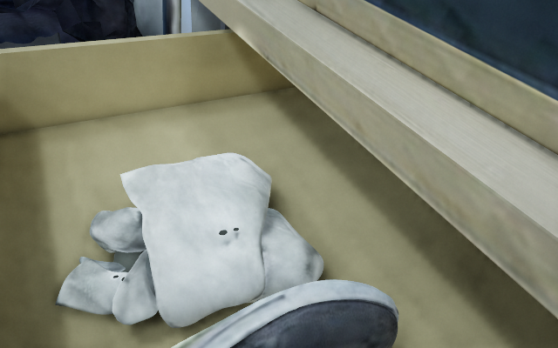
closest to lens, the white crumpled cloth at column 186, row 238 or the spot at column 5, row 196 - the white crumpled cloth at column 186, row 238
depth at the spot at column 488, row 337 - 336 mm
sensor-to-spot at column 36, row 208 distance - 405 mm
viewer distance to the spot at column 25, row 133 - 500 mm
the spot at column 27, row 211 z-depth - 400 mm
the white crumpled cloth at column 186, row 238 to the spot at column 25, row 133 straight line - 313 mm
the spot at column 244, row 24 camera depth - 451 mm
